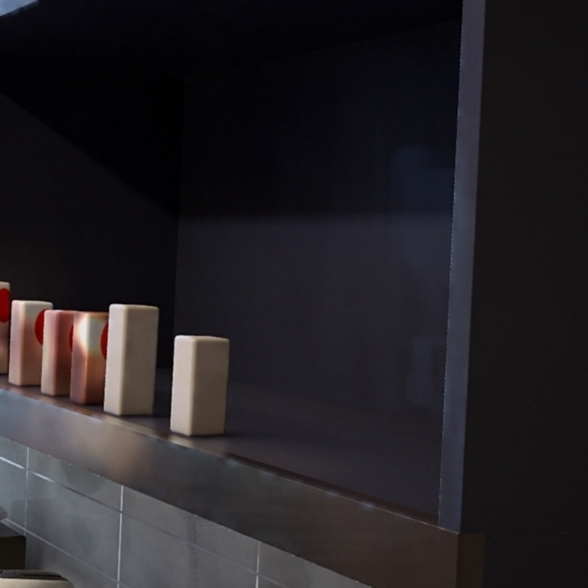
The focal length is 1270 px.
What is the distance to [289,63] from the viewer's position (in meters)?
1.460

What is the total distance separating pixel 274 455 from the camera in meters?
0.939

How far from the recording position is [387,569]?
718mm

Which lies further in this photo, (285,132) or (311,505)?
(285,132)

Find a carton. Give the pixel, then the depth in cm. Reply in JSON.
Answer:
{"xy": [131, 344], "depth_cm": 112.5}

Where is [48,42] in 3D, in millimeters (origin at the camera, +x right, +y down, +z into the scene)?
(-280, -287, 1451)

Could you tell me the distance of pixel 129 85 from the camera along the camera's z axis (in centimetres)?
164.0

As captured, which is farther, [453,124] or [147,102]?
[147,102]

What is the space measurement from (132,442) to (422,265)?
0.373 m

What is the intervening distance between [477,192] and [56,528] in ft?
5.061

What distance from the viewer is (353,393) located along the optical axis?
1.331m

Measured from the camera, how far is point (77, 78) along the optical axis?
5.258ft

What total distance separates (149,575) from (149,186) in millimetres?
541

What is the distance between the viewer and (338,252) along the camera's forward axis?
1.362 m

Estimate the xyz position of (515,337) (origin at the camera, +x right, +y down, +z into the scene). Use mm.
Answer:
(119, 23, 681)

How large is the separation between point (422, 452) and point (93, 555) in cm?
105.4

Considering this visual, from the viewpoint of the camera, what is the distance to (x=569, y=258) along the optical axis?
69.9 centimetres
